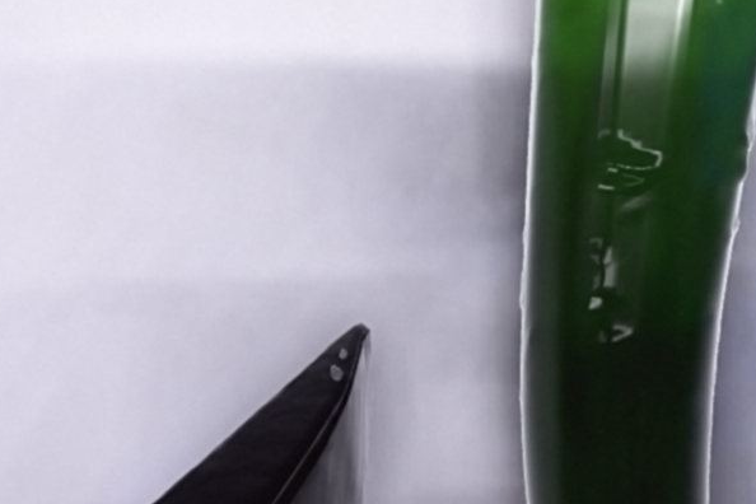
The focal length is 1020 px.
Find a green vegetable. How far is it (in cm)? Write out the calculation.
Location: (673, 68)
Edges: (525, 201), (738, 209)
Apparent span = √((738 - 525)² + (209 - 201)²) = 213 px
Actual span ≈ 2.6 cm
Distance from the camera = focal length × actual span / apparent span = 1020 × 2.6 / 213 = 12.5 cm
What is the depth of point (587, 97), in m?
0.120
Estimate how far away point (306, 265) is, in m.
0.148
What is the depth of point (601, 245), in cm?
12.1
